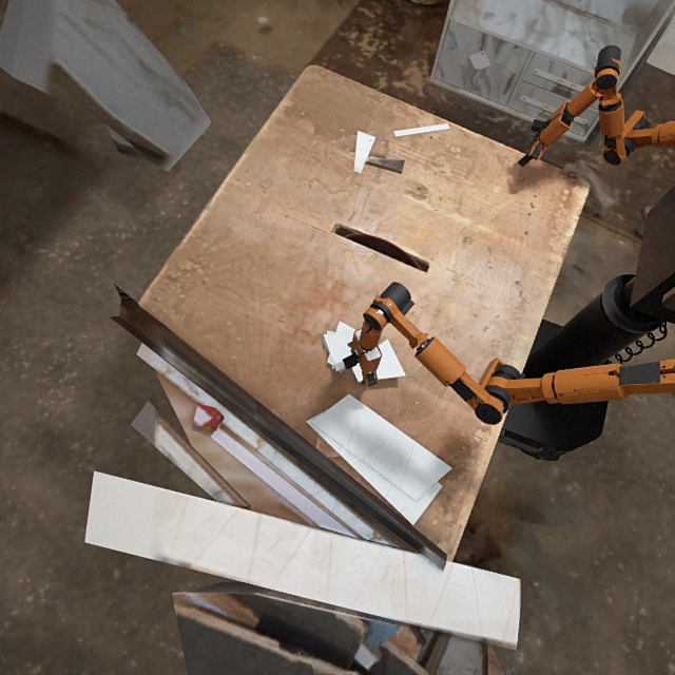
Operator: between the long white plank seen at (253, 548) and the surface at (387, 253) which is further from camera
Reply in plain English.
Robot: Comparing how far the long white plank seen at (253, 548) and the surface at (387, 253) are from the camera, the farther is the surface at (387, 253).
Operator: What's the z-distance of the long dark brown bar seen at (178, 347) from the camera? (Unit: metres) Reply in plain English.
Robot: The distance from the camera to the long dark brown bar seen at (178, 347) comes out to 1.43 metres.
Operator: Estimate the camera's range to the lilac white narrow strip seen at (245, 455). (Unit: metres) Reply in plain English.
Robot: The depth of the lilac white narrow strip seen at (245, 455) is 1.35 metres.
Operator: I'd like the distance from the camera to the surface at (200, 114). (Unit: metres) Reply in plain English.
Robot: The surface at (200, 114) has a depth from the camera of 2.25 metres.
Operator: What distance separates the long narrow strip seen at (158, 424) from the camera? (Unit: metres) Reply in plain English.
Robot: Seen from the camera, the long narrow strip seen at (158, 424) lies at a depth of 1.36 metres.
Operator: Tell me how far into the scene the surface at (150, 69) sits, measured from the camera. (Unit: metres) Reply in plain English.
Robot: The surface at (150, 69) is at a depth of 2.33 metres.
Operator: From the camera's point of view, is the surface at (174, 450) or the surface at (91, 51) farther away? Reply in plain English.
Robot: Of the surface at (91, 51) and the surface at (174, 450), the one farther from the camera is the surface at (91, 51).
